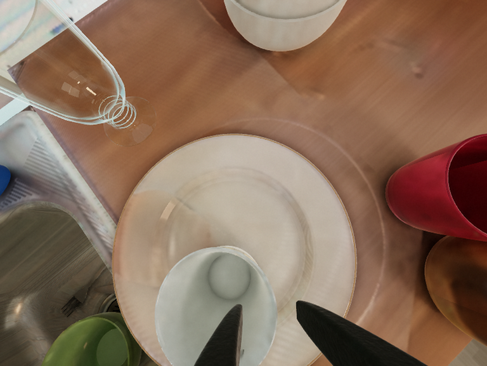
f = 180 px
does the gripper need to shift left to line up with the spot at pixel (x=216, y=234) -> Yes
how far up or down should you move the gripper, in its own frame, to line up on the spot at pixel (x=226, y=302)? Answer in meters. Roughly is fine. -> The gripper should go 0.03 meters down.
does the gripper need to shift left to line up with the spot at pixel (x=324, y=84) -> No
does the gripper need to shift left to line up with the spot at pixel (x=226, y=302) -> Yes
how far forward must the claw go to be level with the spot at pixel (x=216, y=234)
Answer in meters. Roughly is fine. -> I'd say 0.09 meters.
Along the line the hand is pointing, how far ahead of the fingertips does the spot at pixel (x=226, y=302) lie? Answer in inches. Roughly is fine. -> About 3 inches.
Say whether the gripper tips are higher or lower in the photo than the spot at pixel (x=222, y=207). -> The gripper tips are lower in the photo.
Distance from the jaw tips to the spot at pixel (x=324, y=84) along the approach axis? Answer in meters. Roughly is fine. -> About 0.07 meters, forward only.
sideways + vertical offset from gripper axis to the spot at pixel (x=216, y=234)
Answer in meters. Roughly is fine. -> You'd move 0.04 meters left and 0.04 meters up.
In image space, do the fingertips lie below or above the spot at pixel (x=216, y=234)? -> The fingertips appear below the spot at pixel (x=216, y=234) in the photo.
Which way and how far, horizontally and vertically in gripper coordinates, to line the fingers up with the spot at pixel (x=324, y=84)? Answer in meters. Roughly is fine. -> The gripper should go 0.10 meters right and 0.24 meters up.
